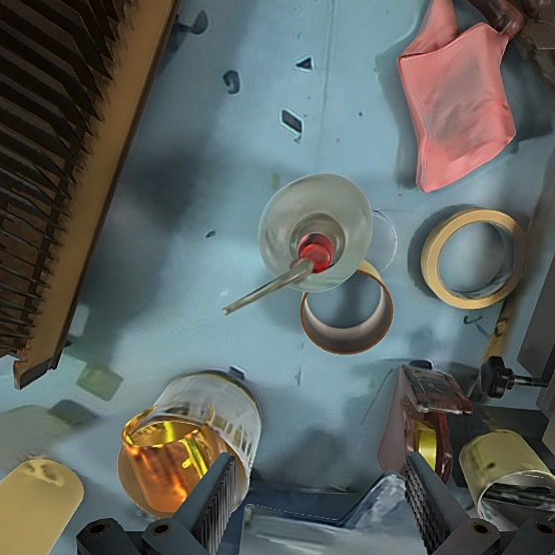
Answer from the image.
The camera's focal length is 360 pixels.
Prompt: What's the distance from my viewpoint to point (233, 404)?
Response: Its depth is about 39.5 cm.

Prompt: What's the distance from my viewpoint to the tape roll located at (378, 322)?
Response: Its depth is about 36.3 cm.

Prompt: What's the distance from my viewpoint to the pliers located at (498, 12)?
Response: Its depth is about 28.4 cm.

